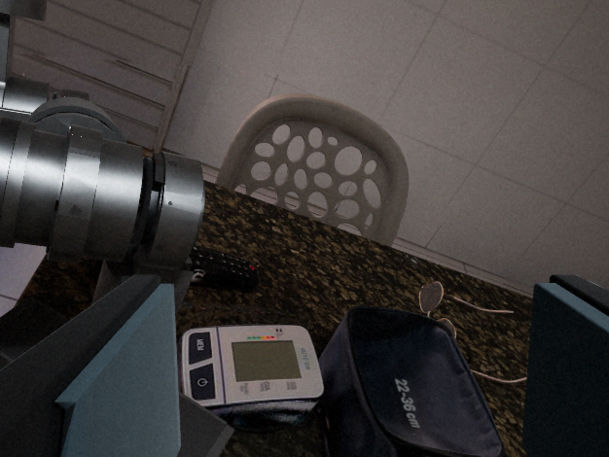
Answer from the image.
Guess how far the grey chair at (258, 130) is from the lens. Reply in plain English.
Around 39.7 inches.
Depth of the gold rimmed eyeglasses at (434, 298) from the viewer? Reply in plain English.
It's roughly 30.8 inches from the lens.
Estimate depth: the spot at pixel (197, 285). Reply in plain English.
Close to 25.3 inches.
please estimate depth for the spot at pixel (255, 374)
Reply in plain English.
About 20.6 inches from the camera.
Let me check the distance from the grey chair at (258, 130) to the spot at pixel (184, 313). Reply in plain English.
Roughly 19.3 inches.
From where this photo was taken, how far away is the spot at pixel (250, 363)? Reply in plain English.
Roughly 20.9 inches.
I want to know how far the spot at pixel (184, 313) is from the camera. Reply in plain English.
Roughly 23.7 inches from the viewpoint.
